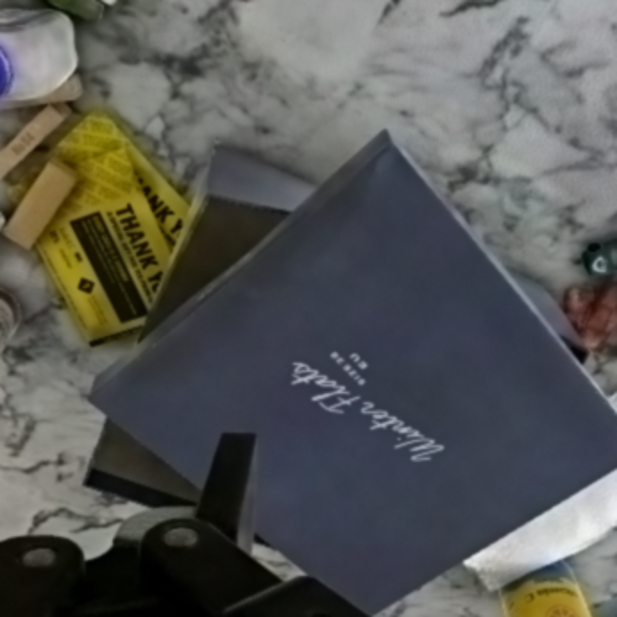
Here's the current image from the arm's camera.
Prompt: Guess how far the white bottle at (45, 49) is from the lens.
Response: 49.2 cm

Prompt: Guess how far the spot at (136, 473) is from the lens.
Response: 65.3 cm

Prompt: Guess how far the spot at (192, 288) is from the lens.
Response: 66.4 cm

